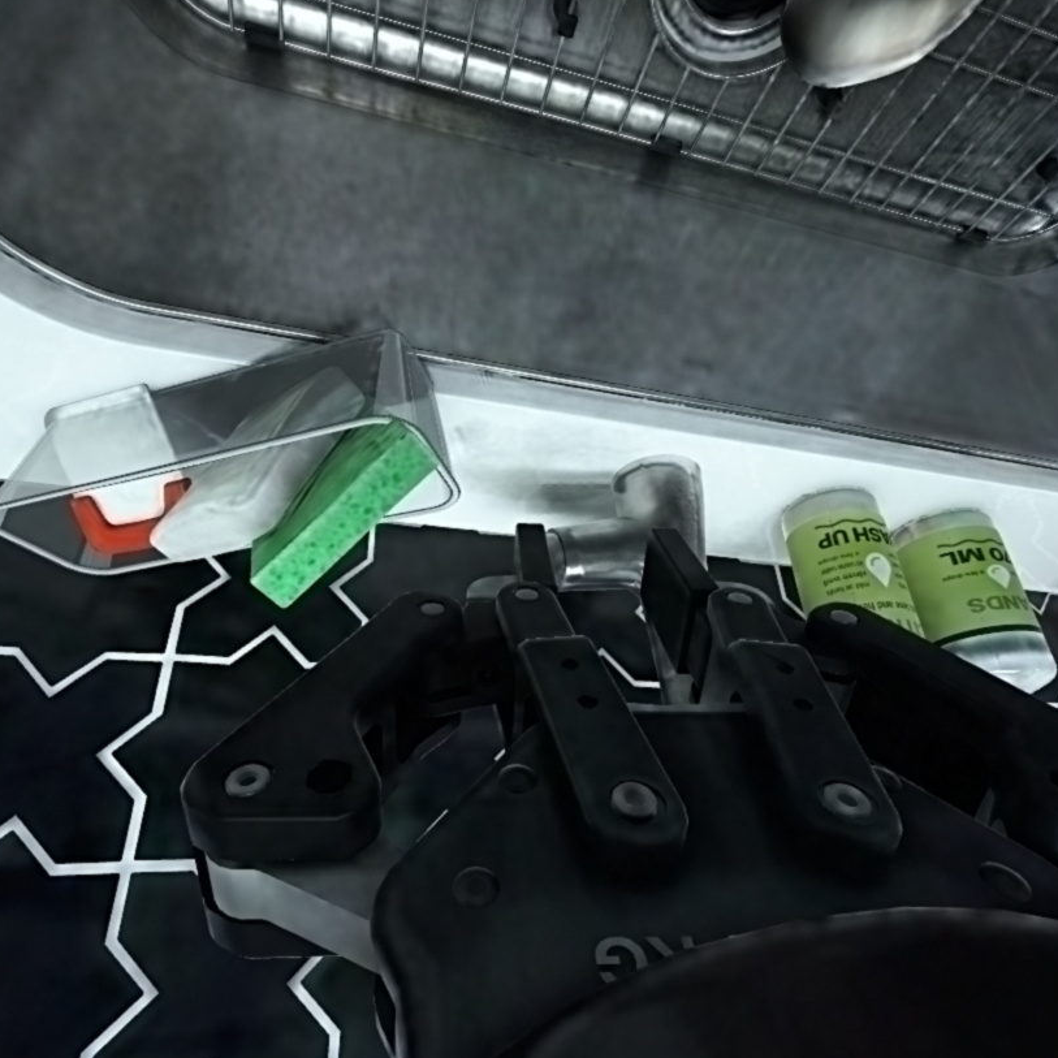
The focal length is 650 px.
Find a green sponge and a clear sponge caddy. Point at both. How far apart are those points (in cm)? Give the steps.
Green sponge: at (354, 471), depth ≈ 23.2 cm
Clear sponge caddy: at (332, 380), depth ≈ 27.6 cm
Gap in the image plane ≈ 4.9 cm
Depth gap = 27.6 - 23.2 = 4.4 cm
Distance = √(gap in the image plane² + depth gap²) = √(4.9² + 4.4²) = 6.6 cm
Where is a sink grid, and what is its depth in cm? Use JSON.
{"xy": [564, 4], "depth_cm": 37.5}
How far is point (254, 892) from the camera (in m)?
0.080
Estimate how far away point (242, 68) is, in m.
0.380
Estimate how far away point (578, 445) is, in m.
0.376
